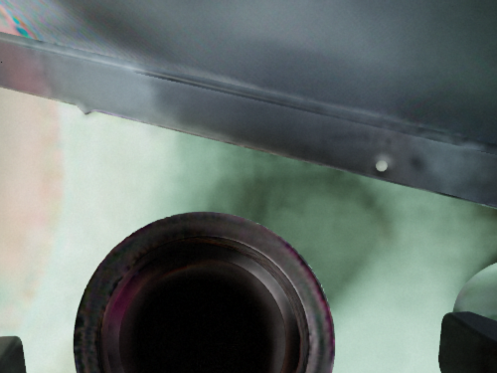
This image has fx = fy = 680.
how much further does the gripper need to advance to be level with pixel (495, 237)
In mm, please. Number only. 115
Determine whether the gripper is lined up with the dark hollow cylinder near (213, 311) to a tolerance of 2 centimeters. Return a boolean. false
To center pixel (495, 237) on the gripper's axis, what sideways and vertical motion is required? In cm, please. 10.2 to the right, then 2.2 down
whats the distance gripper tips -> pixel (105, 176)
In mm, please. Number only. 134
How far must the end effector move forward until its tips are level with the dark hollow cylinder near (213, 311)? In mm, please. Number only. 92
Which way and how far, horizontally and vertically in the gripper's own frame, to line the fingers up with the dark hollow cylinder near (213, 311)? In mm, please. 3 to the right, then 37 down
